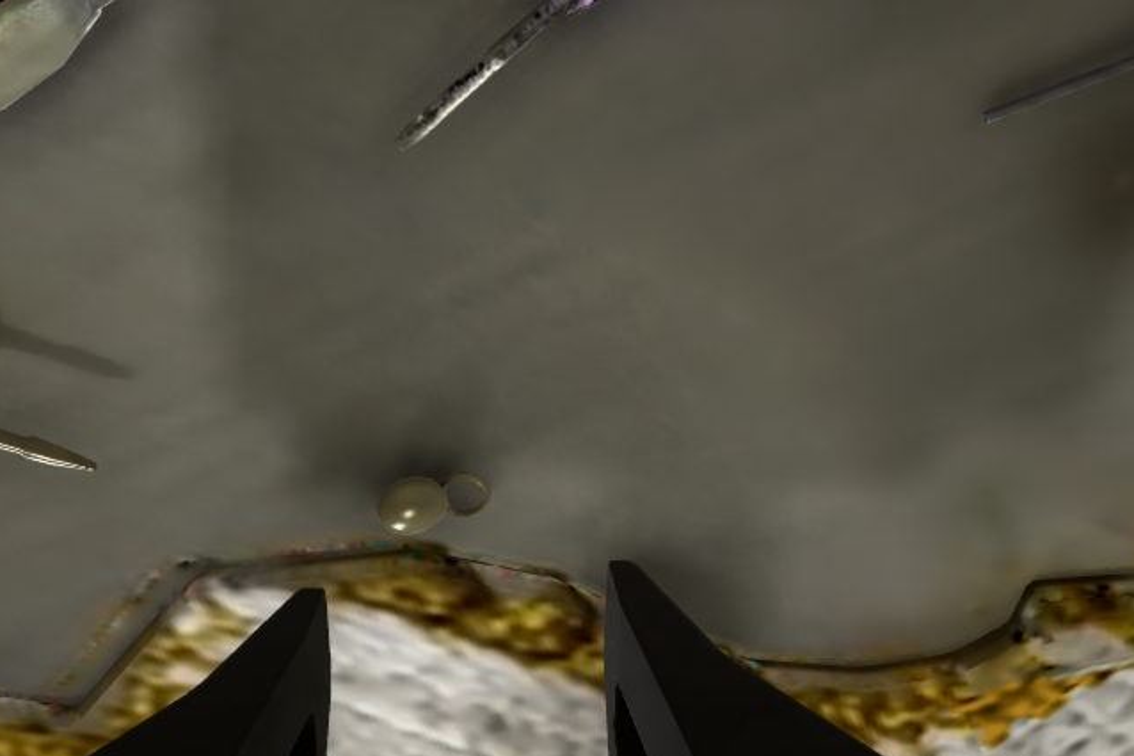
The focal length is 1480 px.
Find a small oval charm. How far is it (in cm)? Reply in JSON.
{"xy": [415, 500], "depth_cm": 18.8}
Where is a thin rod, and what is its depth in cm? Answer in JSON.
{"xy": [1092, 73], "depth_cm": 16.3}
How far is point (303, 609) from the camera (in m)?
0.157
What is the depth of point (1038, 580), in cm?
19.9
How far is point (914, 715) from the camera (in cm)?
20.6
